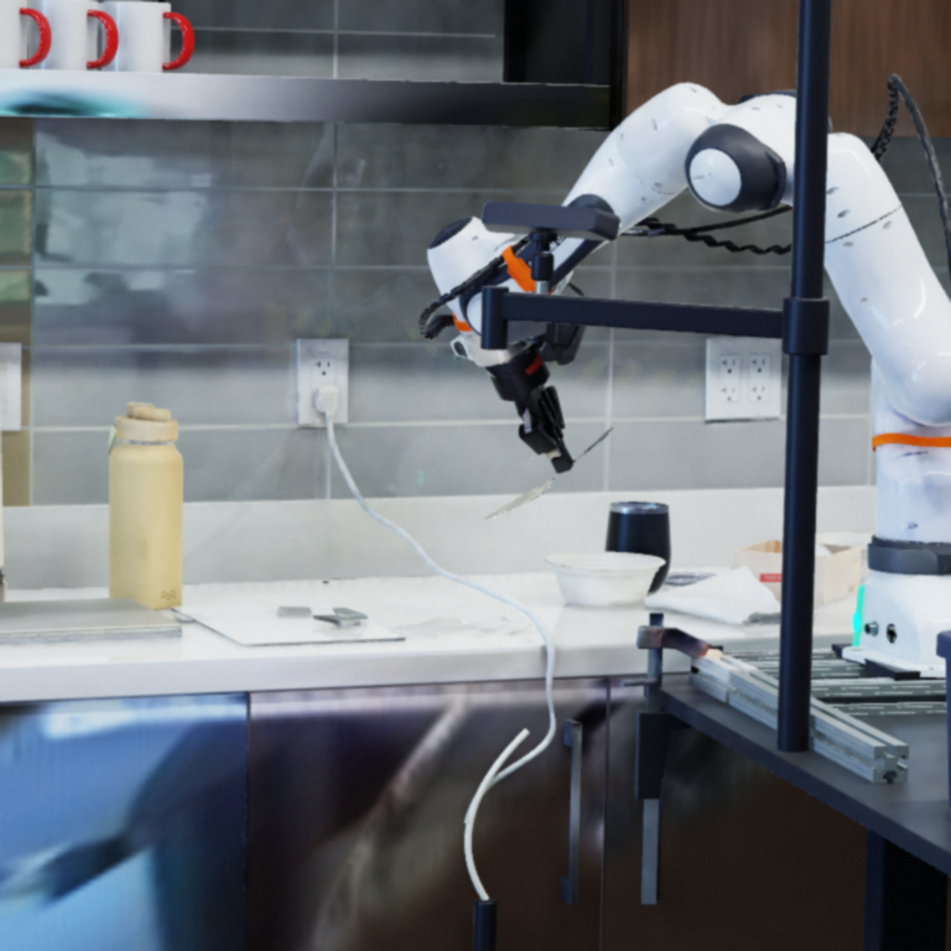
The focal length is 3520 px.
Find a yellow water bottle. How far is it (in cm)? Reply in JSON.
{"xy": [140, 495], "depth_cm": 436.5}
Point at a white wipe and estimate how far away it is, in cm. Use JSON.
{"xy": [731, 607], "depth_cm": 437.7}
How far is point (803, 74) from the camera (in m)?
3.68
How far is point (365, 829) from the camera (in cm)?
412.8
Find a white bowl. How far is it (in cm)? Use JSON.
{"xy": [613, 588], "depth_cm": 446.4}
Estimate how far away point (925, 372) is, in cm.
399.6
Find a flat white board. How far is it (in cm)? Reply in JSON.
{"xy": [352, 623], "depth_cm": 422.5}
